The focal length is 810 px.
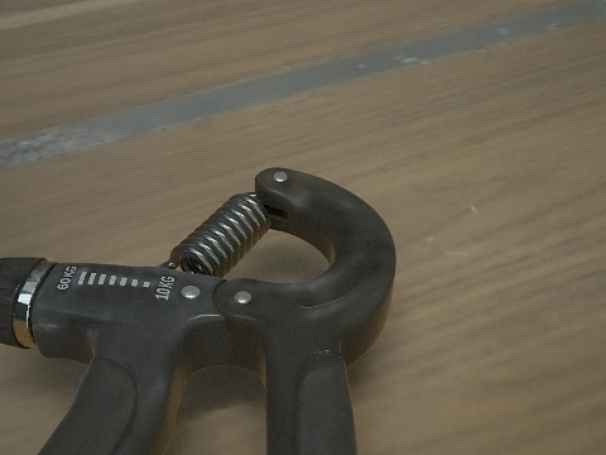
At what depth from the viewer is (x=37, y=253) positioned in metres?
0.27

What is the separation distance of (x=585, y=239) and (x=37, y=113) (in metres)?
0.21

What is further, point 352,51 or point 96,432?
point 352,51

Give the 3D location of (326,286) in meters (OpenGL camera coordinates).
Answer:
(0.006, -0.014, -0.197)

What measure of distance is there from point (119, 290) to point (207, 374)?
49 millimetres

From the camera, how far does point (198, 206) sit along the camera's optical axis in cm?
28.1

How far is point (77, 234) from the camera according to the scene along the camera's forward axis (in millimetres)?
271

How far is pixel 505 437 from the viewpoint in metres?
0.21

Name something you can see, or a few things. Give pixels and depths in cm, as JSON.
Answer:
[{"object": "black grip trainer", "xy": [196, 319], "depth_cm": 18.8}]

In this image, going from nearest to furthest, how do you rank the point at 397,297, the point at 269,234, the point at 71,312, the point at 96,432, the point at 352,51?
1. the point at 96,432
2. the point at 71,312
3. the point at 397,297
4. the point at 269,234
5. the point at 352,51

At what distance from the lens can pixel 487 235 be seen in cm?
26.9

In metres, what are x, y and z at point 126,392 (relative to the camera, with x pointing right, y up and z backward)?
(-0.037, -0.034, -0.170)

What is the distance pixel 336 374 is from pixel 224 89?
0.18 m

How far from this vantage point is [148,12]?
377 mm

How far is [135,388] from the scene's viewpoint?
0.17 meters

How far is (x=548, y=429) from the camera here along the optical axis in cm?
21.6

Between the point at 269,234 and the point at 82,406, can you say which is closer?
the point at 82,406

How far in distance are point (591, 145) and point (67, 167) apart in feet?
0.64
